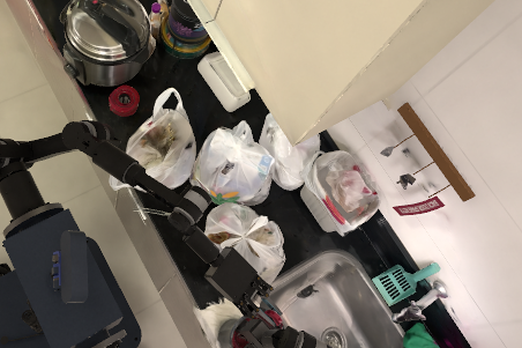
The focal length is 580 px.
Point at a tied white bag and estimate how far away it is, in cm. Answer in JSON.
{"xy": [226, 153], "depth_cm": 168.8}
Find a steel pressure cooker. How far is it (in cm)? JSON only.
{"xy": [81, 63], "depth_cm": 175.2}
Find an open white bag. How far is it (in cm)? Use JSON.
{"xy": [165, 162], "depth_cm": 167.7}
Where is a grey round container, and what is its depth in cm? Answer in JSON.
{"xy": [230, 326], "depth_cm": 161.2}
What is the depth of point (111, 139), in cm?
164.0
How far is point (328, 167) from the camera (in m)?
1.794
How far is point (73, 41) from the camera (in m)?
1.724
